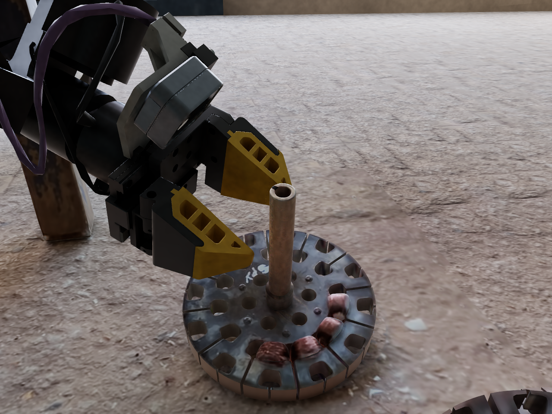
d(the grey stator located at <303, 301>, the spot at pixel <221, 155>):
12.0 cm
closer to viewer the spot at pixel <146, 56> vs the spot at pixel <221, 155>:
the spot at pixel <221, 155>
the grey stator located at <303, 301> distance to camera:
36.3 cm
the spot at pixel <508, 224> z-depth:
54.3 cm
